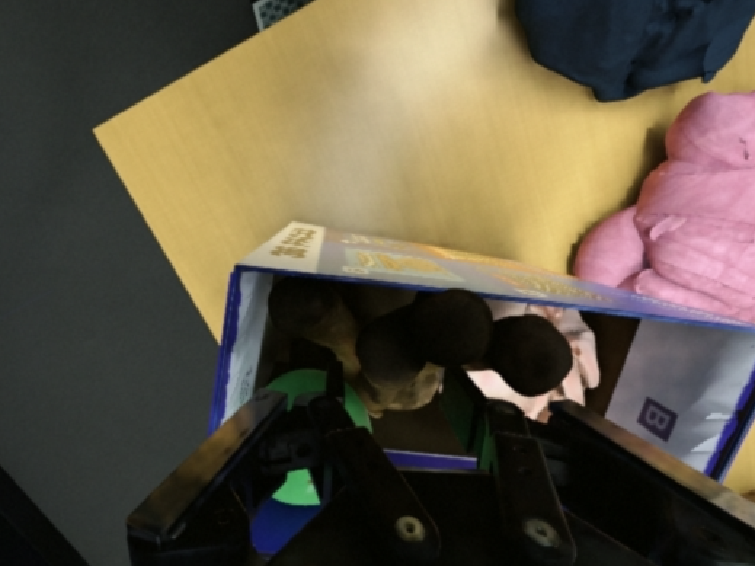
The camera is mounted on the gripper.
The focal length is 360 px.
### For the TCP to reach the surface at (x=527, y=227), what translation is needed in the TCP frame?
A) left: 163 mm, then up: 61 mm, then forward: 215 mm
B) left: 163 mm, then down: 61 mm, then forward: 215 mm
C) right: 163 mm, then down: 61 mm, then forward: 215 mm
D) right: 163 mm, then up: 61 mm, then forward: 215 mm
D) right: 163 mm, then up: 61 mm, then forward: 215 mm

### Moving forward 370 mm along where it's aimed, does the hand stay short of the surface at (x=275, y=31)?
A) Yes
B) No
B) No

### Find the gripper displacement, left-right and up-down in the camera view, that aligns it with the surface at (x=291, y=392).
A) right: 51 mm, then down: 20 mm
B) left: 51 mm, then down: 20 mm
B) left: 51 mm, then down: 20 mm

### From the jaws, how far left or right is the surface at (x=275, y=31)?
A) left: 78 mm
B) right: 78 mm
A) left: 78 mm

### The surface at (x=275, y=31) - up or down from the gripper axis in the wrist image?
A) down
B) up
B) up

